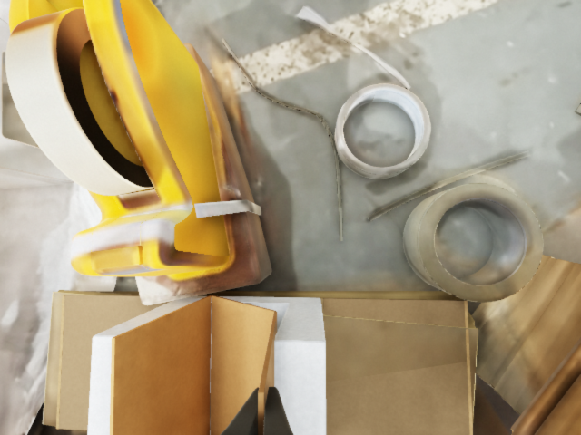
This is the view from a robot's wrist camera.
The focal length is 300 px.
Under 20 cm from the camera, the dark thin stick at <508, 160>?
no
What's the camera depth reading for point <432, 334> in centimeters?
27 cm
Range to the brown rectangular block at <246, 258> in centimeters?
26 cm
